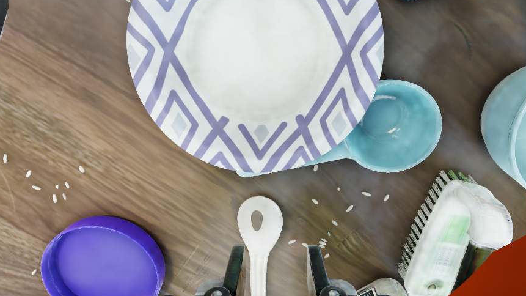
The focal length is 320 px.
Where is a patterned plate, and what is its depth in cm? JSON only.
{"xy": [297, 65], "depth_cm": 22.3}
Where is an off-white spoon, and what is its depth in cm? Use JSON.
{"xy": [254, 240], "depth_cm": 26.4}
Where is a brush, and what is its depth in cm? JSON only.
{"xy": [482, 227], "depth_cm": 19.7}
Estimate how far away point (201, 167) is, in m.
0.24
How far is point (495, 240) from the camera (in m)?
0.20
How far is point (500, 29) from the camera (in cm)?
22.0
